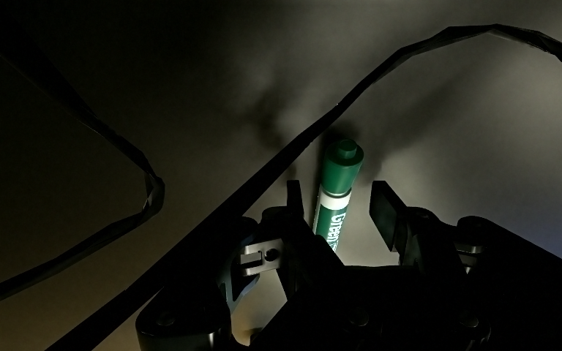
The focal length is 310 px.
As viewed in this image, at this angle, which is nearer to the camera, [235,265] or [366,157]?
[235,265]

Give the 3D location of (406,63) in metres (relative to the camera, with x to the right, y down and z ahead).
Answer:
(0.050, -0.045, 0.122)

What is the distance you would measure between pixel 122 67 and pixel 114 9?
22mm

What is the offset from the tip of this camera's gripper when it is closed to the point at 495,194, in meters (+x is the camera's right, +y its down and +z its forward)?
(0.102, 0.000, 0.016)

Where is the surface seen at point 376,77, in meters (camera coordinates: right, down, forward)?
(0.021, -0.021, 0.066)

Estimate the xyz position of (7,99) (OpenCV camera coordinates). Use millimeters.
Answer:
(-118, -33, 132)

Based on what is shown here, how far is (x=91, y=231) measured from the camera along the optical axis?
0.22m

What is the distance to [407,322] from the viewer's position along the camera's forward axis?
8.0 cm

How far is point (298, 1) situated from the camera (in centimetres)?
10.4

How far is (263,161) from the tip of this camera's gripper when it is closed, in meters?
0.04

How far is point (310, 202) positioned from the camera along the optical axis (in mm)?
194

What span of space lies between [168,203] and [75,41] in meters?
0.10

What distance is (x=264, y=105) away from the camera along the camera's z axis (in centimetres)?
13.7

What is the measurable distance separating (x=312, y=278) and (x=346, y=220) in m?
0.13

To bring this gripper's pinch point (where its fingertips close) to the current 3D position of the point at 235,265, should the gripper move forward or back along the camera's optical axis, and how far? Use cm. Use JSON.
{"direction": "back", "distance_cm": 5.1}

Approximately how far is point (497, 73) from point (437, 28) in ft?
0.12

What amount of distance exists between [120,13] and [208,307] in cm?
10.2

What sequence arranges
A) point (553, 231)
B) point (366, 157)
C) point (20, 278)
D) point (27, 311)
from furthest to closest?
point (27, 311) > point (553, 231) > point (366, 157) > point (20, 278)

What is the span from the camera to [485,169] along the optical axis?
0.562 ft

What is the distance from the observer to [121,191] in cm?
18.3

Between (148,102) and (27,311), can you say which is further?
(27,311)

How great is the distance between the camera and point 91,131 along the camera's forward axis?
147 millimetres

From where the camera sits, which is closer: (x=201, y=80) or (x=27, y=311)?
(x=201, y=80)

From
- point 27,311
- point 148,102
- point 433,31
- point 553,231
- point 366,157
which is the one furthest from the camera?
point 27,311

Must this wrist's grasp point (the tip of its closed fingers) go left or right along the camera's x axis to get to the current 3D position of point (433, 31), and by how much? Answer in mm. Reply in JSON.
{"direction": "right", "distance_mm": 26}

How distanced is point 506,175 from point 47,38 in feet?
0.75

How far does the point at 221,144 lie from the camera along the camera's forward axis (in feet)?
0.51
